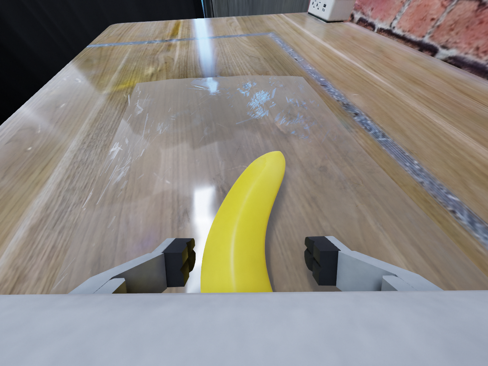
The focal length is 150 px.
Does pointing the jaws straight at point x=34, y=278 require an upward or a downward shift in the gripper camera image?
down

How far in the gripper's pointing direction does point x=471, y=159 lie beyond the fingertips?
7.6 centimeters

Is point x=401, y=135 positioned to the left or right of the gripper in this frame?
right

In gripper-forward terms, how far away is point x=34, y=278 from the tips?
0.9 centimeters

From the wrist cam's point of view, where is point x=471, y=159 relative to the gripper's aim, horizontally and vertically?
23.5 centimeters to the right, 5.4 centimeters up

